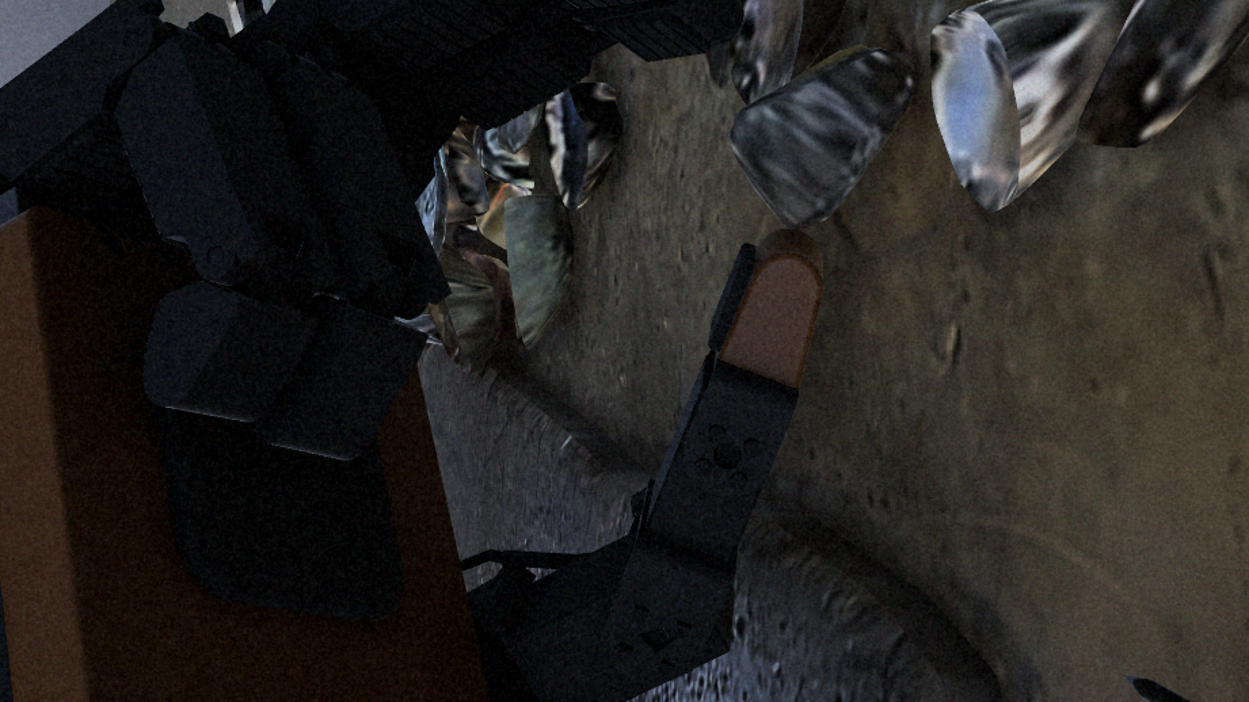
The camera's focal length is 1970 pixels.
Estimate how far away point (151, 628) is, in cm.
35.5
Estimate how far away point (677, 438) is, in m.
0.45
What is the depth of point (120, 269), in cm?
39.2
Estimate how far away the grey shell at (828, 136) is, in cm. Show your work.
Real size ≈ 4.2 cm
Endpoints: (751, 183), (913, 86)
Size in pixels = √((913 − 751)² + (183 − 86)²) = 189 px
Depth = focal length × real size / size in pixels = 1970 × 4.2 / 189 = 43.8 cm
